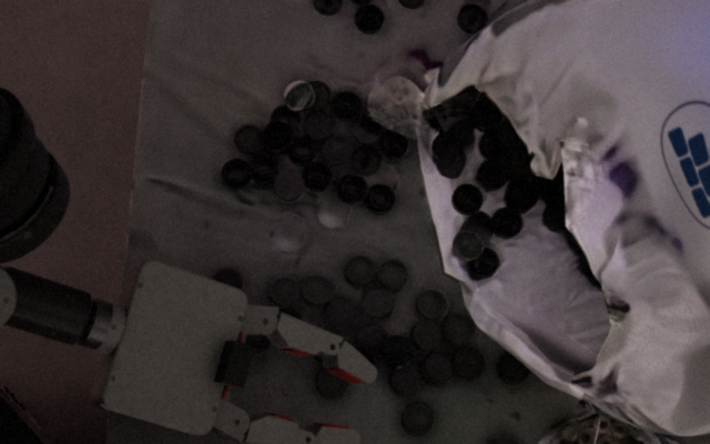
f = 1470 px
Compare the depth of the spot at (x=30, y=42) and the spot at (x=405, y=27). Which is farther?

spot at (x=30, y=42)

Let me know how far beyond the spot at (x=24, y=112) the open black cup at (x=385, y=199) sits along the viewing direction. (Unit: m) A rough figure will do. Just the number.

0.6

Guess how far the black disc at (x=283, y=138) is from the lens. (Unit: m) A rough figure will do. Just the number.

1.6

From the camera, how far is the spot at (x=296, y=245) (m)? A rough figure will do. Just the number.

1.6

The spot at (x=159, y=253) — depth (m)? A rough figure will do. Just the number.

1.6

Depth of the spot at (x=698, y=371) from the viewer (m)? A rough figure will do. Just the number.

1.5

